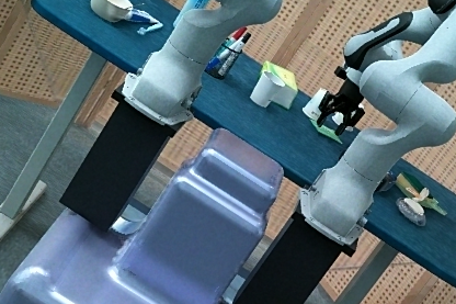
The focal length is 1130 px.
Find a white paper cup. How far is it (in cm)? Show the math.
Position in the image: (260, 91)
Edges: (260, 105), (275, 75)
Size in pixels = √((275 − 260)² + (105 − 75)²) = 34 px
Actual size ≈ 10.0 cm
Distance from the camera = focal length × actual size ÷ size in pixels = 1130 × 10.0 ÷ 34 = 332.4 cm
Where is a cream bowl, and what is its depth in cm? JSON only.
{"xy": [113, 4], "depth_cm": 297.9}
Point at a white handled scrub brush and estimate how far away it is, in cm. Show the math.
Position in the image: (417, 217)
Edges: (396, 204), (421, 206)
Size in pixels = √((421 − 396)² + (206 − 204)²) = 25 px
Actual size ≈ 7.0 cm
Distance from the camera = focal length × actual size ÷ size in pixels = 1130 × 7.0 ÷ 25 = 316.4 cm
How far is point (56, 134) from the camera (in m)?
3.28
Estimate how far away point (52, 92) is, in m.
4.14
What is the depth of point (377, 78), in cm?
261.2
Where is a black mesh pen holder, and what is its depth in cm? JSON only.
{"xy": [214, 70], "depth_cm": 319.7}
